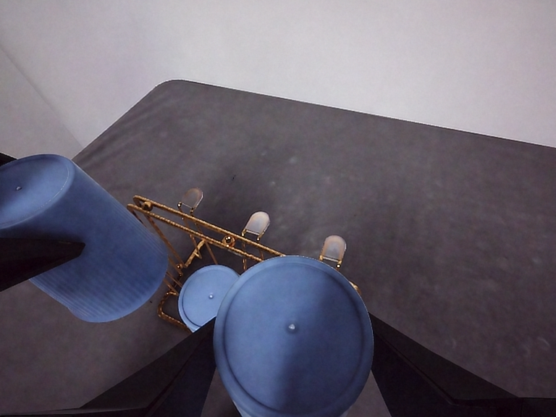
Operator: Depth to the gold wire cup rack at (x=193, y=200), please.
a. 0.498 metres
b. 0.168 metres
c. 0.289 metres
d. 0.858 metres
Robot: c. 0.289 metres
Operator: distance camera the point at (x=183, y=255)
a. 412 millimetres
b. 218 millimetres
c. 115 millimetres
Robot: a. 412 millimetres
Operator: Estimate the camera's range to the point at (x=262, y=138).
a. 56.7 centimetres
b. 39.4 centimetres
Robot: a. 56.7 centimetres
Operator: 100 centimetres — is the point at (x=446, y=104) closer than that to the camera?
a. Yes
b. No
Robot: a. Yes
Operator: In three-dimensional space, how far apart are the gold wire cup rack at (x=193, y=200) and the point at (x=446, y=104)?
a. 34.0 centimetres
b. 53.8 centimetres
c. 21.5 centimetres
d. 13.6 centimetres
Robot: b. 53.8 centimetres
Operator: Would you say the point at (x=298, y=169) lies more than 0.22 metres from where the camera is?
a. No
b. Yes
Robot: b. Yes
